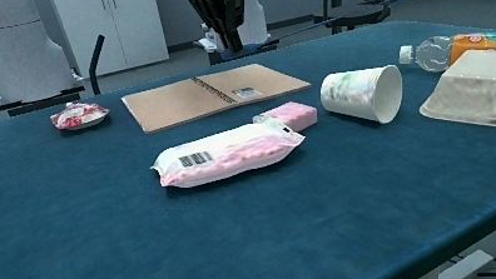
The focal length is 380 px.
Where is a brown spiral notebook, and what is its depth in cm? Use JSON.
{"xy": [162, 115], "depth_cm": 62.4}
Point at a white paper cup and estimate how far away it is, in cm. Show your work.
Location: (377, 95)
Opposite edges: (320, 94), (402, 94)
Apparent span = 402 - 320 = 82 px
Real span ≈ 11.1 cm
Distance = focal length × real span / apparent span = 380 × 11.1 / 82 = 51.4 cm
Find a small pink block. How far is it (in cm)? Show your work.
Location: (292, 116)
Opposite edges: (266, 111), (316, 121)
Apparent span = √((316 - 266)² + (121 - 111)²) = 51 px
Real span ≈ 7.2 cm
Distance = focal length × real span / apparent span = 380 × 7.2 / 51 = 53.6 cm
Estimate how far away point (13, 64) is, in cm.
75.7
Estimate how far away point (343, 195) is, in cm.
38.3
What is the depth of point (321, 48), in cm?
90.4
